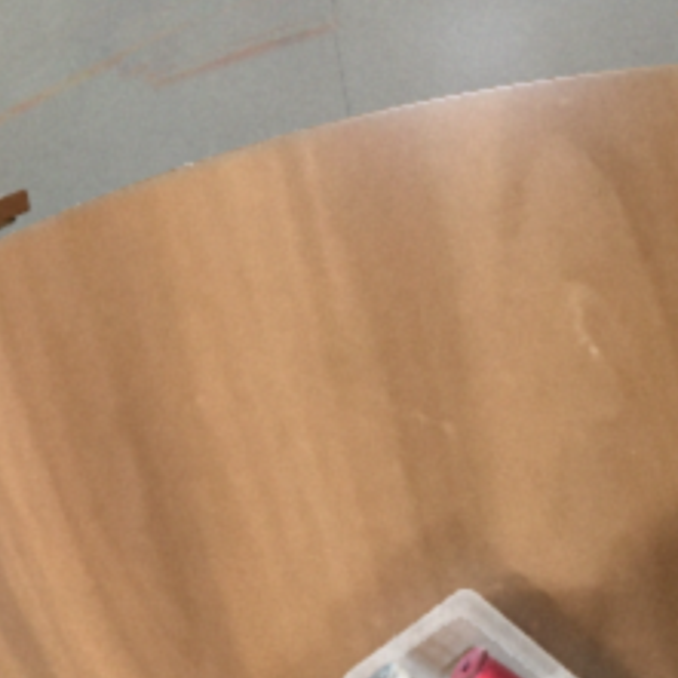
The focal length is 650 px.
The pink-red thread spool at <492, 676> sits 19 cm from the camera.
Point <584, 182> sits 16 cm from the camera.
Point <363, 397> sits 19 cm from the camera.
